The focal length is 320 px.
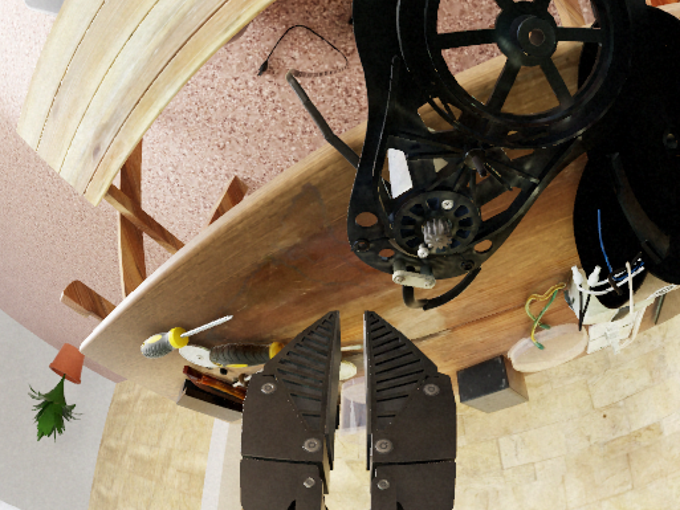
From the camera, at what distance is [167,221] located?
1248 millimetres

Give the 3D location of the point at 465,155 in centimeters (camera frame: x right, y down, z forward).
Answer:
(4.5, -3.6, 10.4)

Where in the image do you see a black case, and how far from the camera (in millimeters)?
(231, 411), 480 millimeters

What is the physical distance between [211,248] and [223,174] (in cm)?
92.4

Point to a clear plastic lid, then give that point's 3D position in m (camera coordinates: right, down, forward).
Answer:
(525, 355), at (0.228, 0.123, 0.331)

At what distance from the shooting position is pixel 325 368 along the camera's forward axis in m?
0.108

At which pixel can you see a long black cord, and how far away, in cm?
(312, 110), 19.2 cm

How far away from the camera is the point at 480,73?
0.478ft

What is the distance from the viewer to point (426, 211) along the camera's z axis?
12.7 cm

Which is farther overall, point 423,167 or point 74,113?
point 74,113

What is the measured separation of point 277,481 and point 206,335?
0.341 m

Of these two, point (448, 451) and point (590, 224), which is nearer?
point (448, 451)

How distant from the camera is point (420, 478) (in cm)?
6.6

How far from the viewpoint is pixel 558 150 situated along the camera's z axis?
0.101 meters

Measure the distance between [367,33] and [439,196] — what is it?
68 millimetres

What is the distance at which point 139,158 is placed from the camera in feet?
2.680

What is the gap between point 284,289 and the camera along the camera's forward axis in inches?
11.35

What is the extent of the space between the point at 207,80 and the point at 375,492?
1050mm

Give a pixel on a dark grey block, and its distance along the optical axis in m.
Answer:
(507, 390), 0.341 m

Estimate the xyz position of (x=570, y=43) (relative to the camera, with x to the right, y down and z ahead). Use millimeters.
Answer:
(126, -123, 117)

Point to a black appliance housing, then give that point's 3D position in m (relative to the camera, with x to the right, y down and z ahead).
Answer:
(658, 200), at (0.177, -0.035, 0.112)

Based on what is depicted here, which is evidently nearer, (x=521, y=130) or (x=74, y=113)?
(x=521, y=130)
